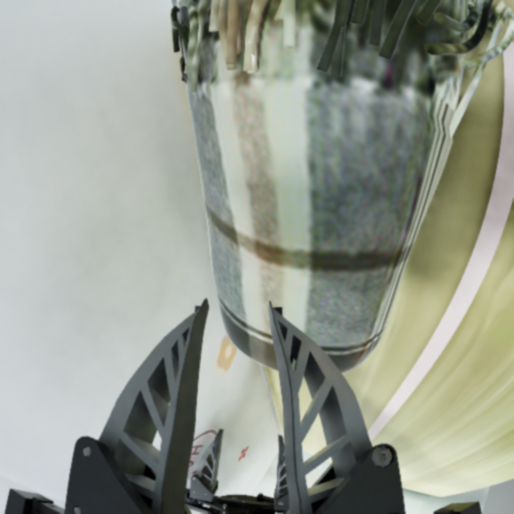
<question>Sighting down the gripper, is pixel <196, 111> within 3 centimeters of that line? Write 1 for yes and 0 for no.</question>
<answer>0</answer>
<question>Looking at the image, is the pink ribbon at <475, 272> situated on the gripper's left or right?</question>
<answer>right</answer>
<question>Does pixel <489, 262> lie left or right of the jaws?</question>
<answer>right</answer>
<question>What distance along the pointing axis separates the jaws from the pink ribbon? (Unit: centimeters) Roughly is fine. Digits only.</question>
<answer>3</answer>
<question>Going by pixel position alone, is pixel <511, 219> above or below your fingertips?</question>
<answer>above</answer>
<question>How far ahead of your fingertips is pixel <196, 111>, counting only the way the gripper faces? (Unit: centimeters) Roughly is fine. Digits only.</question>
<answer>6</answer>
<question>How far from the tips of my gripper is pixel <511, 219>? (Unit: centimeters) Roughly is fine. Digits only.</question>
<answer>16</answer>
